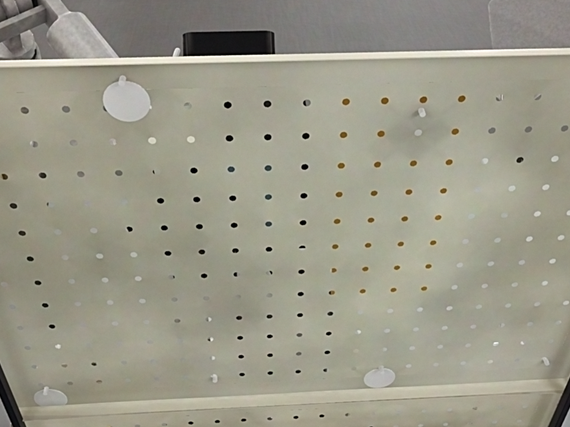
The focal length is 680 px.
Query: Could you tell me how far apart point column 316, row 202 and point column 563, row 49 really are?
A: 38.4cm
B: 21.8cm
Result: B
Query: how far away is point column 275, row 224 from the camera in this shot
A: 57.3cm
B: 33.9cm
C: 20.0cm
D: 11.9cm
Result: A
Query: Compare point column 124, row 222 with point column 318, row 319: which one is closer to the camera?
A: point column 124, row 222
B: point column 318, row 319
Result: A
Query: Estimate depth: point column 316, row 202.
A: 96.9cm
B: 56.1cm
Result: B
